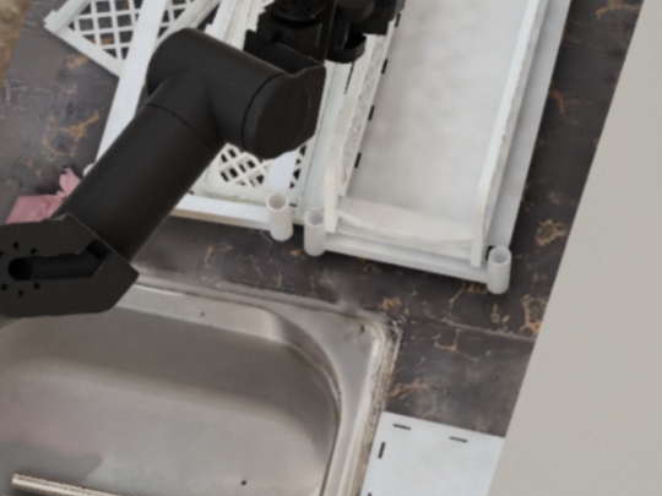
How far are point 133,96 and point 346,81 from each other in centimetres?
20.3

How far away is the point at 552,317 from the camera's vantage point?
2894 mm

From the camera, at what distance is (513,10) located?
14.800 ft

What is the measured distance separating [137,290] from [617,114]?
4.846ft

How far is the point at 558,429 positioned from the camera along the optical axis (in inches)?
112.44

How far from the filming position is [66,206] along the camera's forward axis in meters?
3.973

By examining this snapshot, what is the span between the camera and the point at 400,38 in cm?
449.5

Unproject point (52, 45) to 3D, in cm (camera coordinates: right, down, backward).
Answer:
(-26.0, -18.9, -452.8)

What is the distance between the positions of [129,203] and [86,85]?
555 millimetres

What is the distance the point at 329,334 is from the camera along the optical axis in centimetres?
437.7

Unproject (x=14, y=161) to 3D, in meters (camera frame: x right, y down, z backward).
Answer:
(-0.291, -0.080, -4.465)

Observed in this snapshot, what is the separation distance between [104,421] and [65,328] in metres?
0.102

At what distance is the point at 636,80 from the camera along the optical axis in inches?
117.33

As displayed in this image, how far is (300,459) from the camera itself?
4465mm

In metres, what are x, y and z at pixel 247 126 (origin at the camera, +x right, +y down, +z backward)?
(-0.069, -0.100, -3.985)

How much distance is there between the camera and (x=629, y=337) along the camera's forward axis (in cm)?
288.9
